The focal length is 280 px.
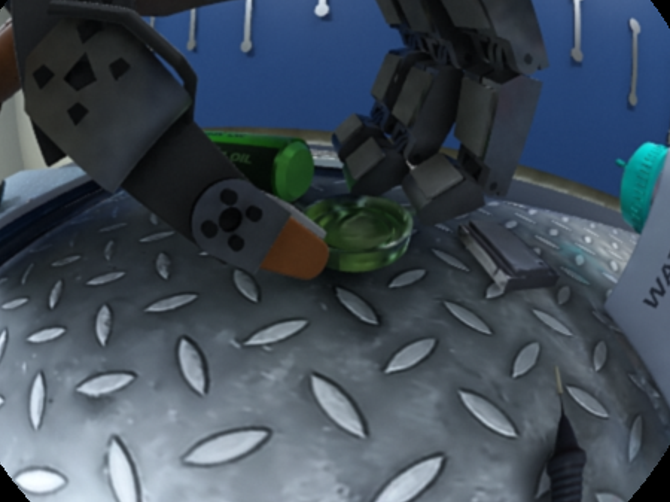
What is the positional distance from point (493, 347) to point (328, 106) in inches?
23.22

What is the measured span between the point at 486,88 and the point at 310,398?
0.132 meters

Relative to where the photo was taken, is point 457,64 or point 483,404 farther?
point 457,64

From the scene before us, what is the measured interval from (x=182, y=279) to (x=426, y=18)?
16.9cm

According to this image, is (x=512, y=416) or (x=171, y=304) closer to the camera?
(x=512, y=416)

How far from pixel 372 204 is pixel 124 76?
0.405 ft

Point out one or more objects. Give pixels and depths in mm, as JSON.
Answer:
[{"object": "green glass cup", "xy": [362, 234], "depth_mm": 125}, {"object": "black multimeter probe", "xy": [563, 437], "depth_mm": 47}]

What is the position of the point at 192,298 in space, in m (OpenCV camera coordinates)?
(-0.060, 0.021, 0.105)

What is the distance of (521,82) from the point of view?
3.14 inches

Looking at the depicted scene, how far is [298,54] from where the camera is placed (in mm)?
504

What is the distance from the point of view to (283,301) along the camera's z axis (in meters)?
0.110

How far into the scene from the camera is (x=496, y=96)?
0.086 metres

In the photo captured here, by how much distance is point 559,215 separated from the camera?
232 mm

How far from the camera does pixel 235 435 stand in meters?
0.060

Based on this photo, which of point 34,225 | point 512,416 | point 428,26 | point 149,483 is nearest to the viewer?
point 149,483

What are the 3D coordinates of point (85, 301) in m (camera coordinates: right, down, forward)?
(-0.117, 0.026, 0.091)

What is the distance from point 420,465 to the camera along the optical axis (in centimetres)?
5.6

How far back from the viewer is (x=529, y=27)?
62 mm
